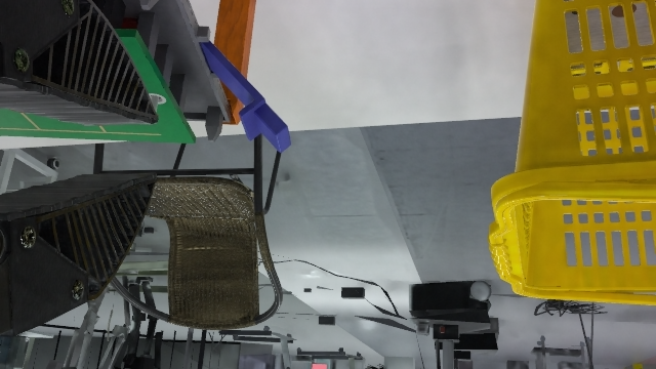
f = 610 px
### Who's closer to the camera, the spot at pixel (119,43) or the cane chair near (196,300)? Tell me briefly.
The spot at pixel (119,43), I think.

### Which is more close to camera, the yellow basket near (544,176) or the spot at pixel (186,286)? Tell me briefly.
The yellow basket near (544,176) is nearer the lens.

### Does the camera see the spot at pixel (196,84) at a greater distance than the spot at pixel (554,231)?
no

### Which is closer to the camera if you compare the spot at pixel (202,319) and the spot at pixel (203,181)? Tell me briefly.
That's the spot at pixel (203,181).

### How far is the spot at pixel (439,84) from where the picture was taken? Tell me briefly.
Maybe 56.8 centimeters.

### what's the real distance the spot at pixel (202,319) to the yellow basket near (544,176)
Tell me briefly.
That's roughly 186.1 centimeters.

